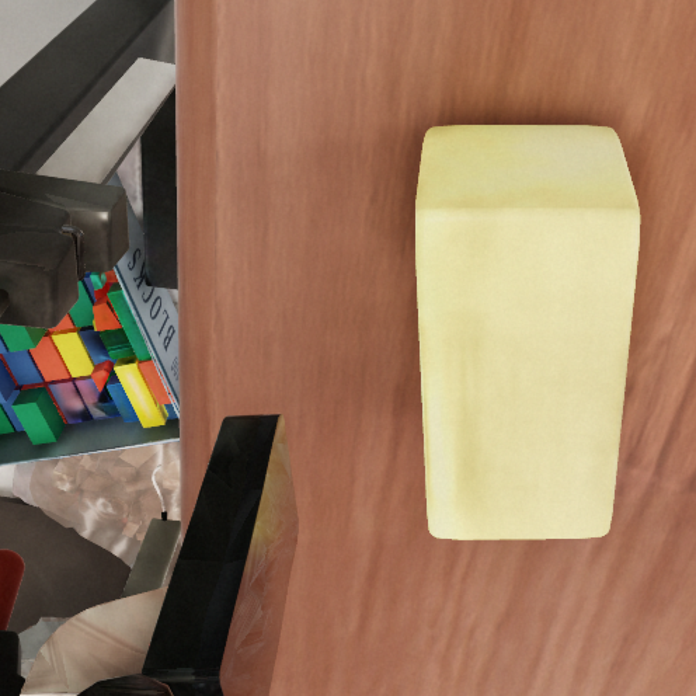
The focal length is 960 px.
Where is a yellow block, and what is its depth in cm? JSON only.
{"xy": [554, 371], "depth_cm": 13.5}
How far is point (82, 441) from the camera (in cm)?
109.1
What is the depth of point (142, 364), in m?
1.036
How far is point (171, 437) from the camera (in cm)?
106.8
